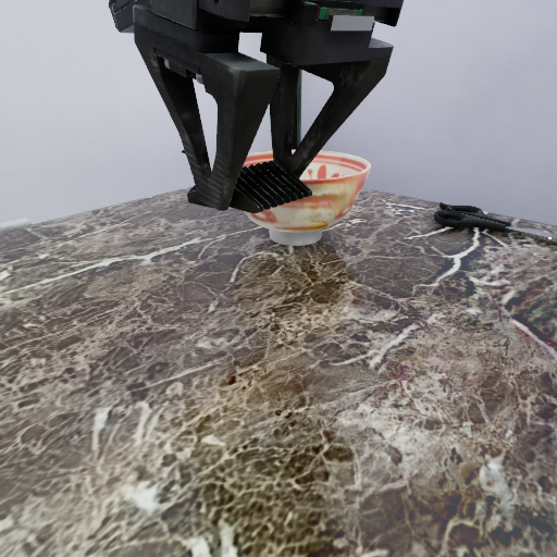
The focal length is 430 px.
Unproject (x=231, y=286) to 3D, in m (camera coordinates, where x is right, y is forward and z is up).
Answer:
(-0.031, 0.281, -0.005)

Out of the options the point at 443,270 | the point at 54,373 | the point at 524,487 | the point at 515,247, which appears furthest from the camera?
the point at 515,247

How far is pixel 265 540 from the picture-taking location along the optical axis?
0.430 feet

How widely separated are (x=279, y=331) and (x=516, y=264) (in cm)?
18.7

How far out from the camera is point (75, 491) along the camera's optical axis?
0.482 feet

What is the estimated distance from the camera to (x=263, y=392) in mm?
190

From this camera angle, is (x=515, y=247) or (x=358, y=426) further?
(x=515, y=247)

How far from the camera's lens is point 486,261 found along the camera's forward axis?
0.312 meters

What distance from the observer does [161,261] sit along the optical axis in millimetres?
318

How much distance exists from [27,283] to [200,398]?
0.175m

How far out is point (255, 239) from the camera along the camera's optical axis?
35.5cm

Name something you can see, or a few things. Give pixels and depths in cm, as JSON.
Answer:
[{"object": "black handled scissors", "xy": [478, 217], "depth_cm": 38.3}, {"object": "black clipper guard comb", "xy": [251, 184], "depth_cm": 22.1}]

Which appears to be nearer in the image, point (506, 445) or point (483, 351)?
point (506, 445)

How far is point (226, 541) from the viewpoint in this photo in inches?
5.16

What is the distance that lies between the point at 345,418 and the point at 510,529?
0.065 meters

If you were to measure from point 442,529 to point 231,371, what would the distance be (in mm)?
107

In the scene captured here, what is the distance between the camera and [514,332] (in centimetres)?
23.0

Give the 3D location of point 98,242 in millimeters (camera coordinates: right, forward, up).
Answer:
(-148, 354, 30)
